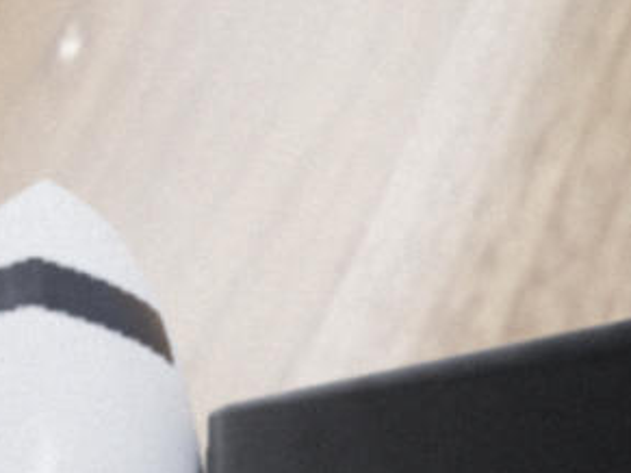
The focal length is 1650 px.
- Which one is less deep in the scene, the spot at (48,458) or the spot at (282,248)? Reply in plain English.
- Comparing the spot at (48,458) with the spot at (282,248), the nearer to the camera is the spot at (48,458).
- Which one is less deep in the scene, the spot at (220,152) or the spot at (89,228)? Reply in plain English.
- Comparing the spot at (220,152) with the spot at (89,228), the nearer to the camera is the spot at (89,228).
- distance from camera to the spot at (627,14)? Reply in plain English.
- The image puts the spot at (627,14) at a depth of 21.6 cm.
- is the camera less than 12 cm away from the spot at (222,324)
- No.
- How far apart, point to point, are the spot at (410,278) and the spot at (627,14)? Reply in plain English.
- A string stretched from the spot at (410,278) to the spot at (627,14) would measure 4.6 cm.
